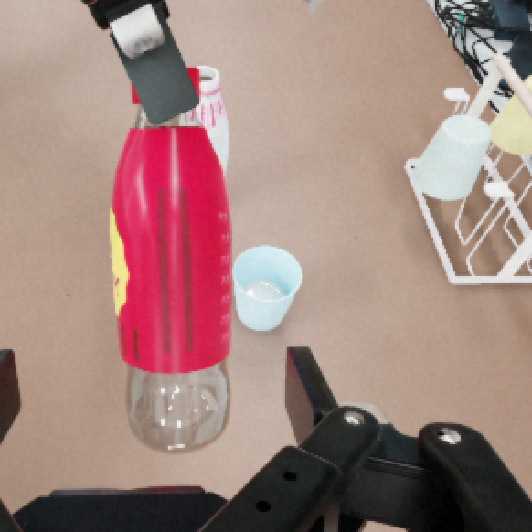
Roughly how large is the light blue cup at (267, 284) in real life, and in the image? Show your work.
Physical span ≈ 9.9 cm
Edge pixels: (267, 246), (267, 330)
Span in pixels = 330 - 246 = 84 px
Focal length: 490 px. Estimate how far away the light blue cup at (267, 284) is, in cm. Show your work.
Distance = focal length * physical span / span in pixels = 490 * 9.9 / 84 = 57.8 cm
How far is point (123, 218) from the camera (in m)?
0.209
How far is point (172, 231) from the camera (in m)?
0.202
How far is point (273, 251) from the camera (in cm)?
56.8
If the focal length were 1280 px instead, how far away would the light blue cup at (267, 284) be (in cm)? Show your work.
Distance = focal length * physical span / span in pixels = 1280 * 9.9 / 84 = 150.9 cm
